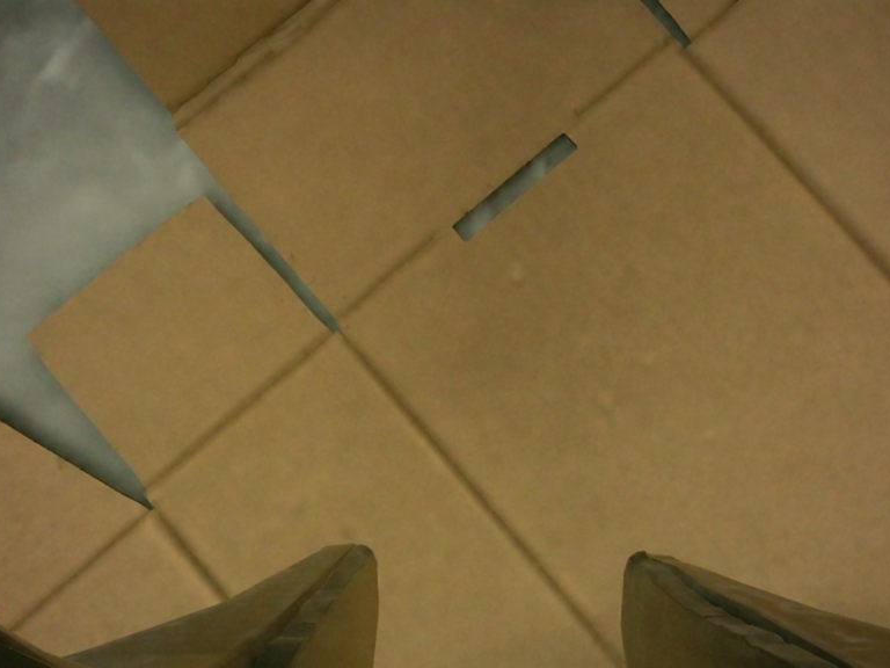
TCP proximity winner point column 168, row 30 vs point column 672, row 479 = point column 672, row 479
point column 737, row 71 lateral offset from jaws (cm) = right 5.2
tool tip to point column 737, row 71 along axis (cm) = 12.4
